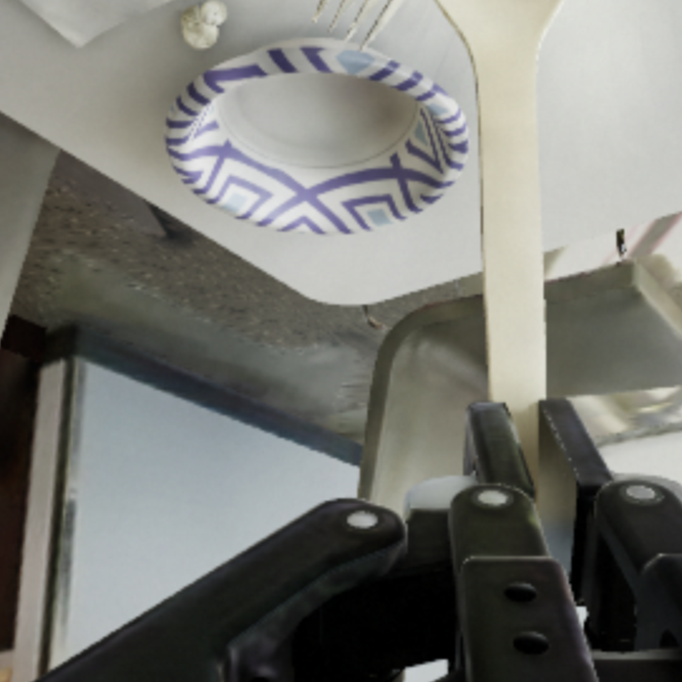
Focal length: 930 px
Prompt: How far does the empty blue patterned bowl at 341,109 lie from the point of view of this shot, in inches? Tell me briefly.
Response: Around 18.8 inches.

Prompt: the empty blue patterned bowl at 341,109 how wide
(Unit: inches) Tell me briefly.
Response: I'd put it at 5.7 inches.

